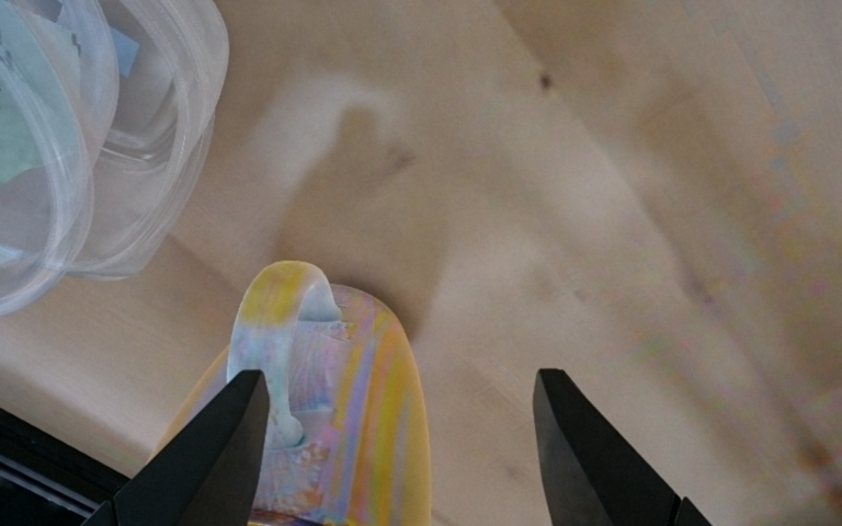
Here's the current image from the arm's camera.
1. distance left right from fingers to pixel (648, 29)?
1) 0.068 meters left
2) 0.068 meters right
2
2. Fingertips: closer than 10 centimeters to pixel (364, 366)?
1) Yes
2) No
1
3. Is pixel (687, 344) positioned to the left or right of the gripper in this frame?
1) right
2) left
1
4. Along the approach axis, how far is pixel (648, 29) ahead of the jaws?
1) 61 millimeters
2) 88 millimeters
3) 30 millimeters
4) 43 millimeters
2
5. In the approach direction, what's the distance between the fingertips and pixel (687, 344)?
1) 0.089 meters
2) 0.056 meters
1
